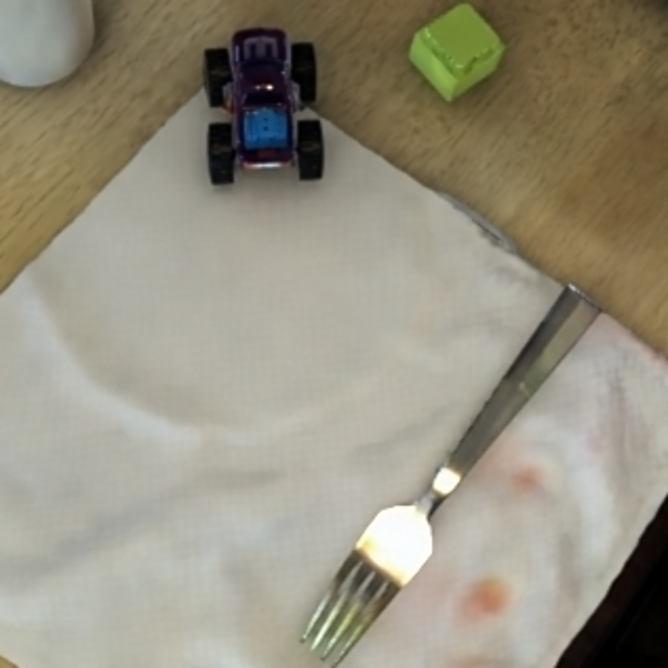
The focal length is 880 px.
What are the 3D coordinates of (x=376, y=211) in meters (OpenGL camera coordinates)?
(0.019, 0.057, -0.416)

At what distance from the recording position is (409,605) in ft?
1.207

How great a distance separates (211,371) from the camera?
388mm

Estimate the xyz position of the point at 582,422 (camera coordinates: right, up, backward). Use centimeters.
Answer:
(10.9, -4.0, -39.4)

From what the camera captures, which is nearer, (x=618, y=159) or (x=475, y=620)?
(x=475, y=620)

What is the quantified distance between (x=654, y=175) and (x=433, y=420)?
166 millimetres

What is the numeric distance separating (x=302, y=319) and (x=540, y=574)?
0.495ft

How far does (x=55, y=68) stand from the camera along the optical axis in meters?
0.413

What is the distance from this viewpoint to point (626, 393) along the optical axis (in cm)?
40.3

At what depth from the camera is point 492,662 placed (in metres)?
0.366

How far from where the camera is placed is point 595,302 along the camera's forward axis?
1.366 feet

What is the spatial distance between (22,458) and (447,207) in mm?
224

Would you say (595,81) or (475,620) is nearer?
(475,620)

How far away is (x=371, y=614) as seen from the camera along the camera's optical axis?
0.359 meters

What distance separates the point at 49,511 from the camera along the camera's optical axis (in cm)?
36.6

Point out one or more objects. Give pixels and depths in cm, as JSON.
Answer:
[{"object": "toy monster truck", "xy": [270, 93], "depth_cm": 37.6}, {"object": "fork", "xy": [399, 548], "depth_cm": 37.2}, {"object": "green block", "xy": [447, 53], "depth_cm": 41.9}]

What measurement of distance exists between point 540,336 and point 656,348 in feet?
0.184
